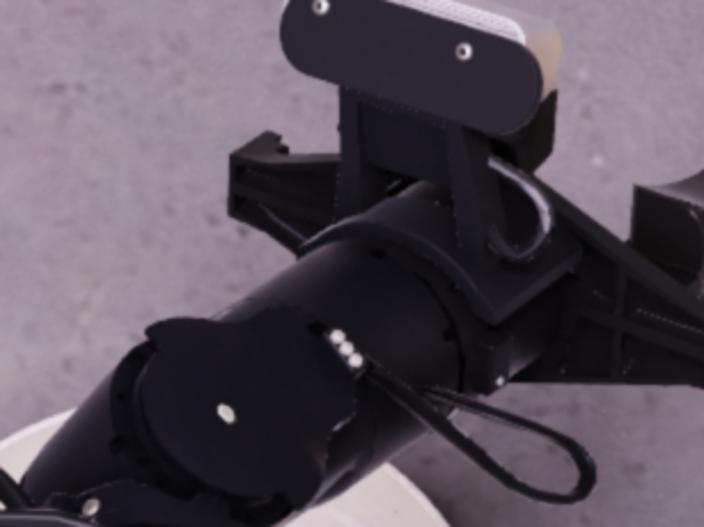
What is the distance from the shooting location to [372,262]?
1.327m

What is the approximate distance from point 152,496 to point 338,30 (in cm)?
15.5

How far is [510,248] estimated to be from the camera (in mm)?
1326

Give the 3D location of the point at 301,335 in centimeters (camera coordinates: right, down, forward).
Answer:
(-1.3, 1.8, 129.2)

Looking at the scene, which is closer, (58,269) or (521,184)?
(521,184)

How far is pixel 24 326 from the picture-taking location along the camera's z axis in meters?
1.640

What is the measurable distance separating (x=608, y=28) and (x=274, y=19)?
11.1 cm

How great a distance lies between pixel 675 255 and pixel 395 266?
89 millimetres

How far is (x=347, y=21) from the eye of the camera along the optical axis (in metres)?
1.332

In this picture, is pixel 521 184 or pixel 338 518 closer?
pixel 521 184

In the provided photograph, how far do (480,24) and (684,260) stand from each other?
0.324 feet

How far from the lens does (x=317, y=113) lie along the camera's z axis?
1679mm

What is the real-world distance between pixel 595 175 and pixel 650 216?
0.968 ft

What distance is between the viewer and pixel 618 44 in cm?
169.3

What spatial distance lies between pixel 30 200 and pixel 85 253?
0.027 meters

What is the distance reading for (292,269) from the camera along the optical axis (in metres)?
1.329

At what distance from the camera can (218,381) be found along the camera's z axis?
126.4 centimetres

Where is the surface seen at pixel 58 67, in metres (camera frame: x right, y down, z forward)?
(-0.097, -0.065, 1.687)

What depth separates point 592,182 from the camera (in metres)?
1.667

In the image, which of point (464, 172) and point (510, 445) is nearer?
point (464, 172)

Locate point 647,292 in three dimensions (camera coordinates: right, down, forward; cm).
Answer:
(7.9, 0.8, 135.9)
